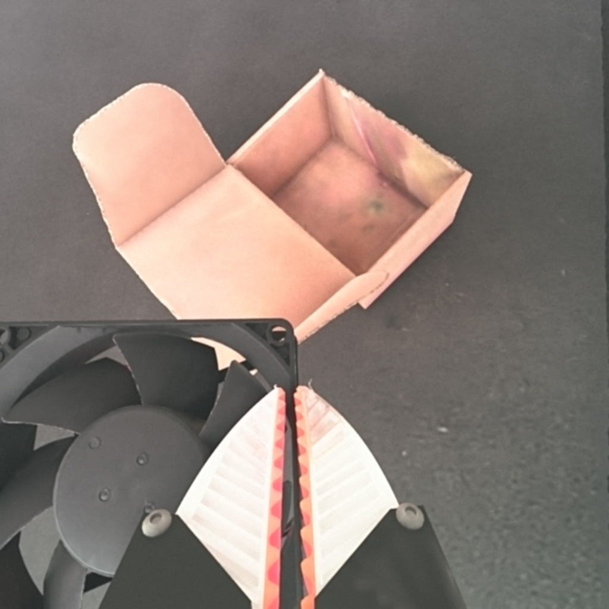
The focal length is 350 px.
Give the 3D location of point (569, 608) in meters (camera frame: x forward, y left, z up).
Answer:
(0.269, -0.202, -0.231)

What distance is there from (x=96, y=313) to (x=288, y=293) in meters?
0.275

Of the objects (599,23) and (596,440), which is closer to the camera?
(596,440)

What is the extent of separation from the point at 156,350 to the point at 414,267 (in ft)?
0.967

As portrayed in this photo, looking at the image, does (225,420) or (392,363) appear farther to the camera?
(392,363)

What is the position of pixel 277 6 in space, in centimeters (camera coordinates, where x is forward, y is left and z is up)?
(47.5, 3.6, 40.1)

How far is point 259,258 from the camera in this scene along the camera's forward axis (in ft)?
0.933

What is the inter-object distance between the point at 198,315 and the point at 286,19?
1.429 ft

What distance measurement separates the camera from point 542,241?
0.336 metres

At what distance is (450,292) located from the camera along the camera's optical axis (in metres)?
0.341

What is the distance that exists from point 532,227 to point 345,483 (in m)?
0.361

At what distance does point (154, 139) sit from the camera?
0.274 metres

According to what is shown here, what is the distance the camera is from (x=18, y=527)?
93mm

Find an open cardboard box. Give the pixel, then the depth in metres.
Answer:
(323, 223), 0.382 metres

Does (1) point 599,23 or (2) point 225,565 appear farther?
(1) point 599,23

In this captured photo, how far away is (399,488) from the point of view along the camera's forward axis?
31.0 cm

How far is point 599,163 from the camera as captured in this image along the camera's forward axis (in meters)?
0.342

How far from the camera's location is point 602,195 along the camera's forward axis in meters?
0.335
